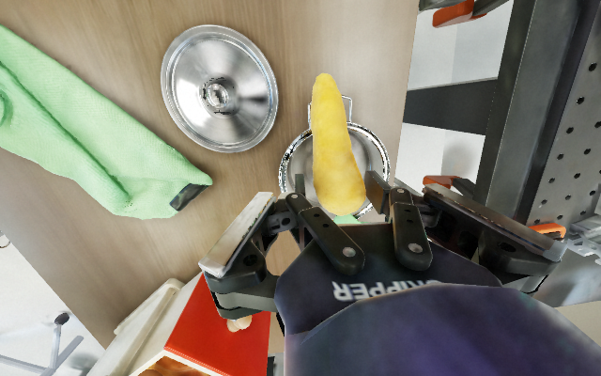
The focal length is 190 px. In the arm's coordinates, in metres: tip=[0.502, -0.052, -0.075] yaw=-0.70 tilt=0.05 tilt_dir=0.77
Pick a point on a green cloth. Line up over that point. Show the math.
Green cloth: at (38, 128)
Going straight down, the gripper lands at: (331, 175)
Offset right in the image ≈ -0.246 m
Offset up in the image ≈ 0.053 m
Image right, in the arm's axes = (cos(yaw), sin(yaw)) = (cos(-0.70), sin(-0.70)) = (0.765, -0.644)
Image up, in the arm's axes = (-sin(yaw), cos(yaw)) = (0.644, 0.765)
Move = offset right * image right + offset up * image up = -0.246 * (0.765, -0.644) + 0.053 * (0.644, 0.765) = (-0.154, 0.199) m
Target = tip + move = (0.502, -0.052) + (-0.154, 0.199) = (0.348, 0.147) m
Length of the move = sqrt((-0.154)^2 + 0.199^2) = 0.252 m
Lined up already (within 0.02 m)? 0.252 >= 0.02, so no
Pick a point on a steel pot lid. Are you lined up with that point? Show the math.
Steel pot lid: at (214, 86)
Going straight down, the gripper lands at: (331, 175)
Offset right in the image ≈ -0.095 m
Offset up in the image ≈ 0.079 m
Image right, in the arm's axes = (cos(yaw), sin(yaw)) = (cos(-0.70), sin(-0.70)) = (0.765, -0.644)
Image up, in the arm's axes = (-sin(yaw), cos(yaw)) = (0.644, 0.765)
Move = offset right * image right + offset up * image up = -0.095 * (0.765, -0.644) + 0.079 * (0.644, 0.765) = (-0.022, 0.122) m
Target = tip + move = (0.502, -0.052) + (-0.022, 0.122) = (0.480, 0.070) m
Length of the move = sqrt((-0.022)^2 + 0.122^2) = 0.124 m
Lined up (within 0.02 m)? 0.124 >= 0.02, so no
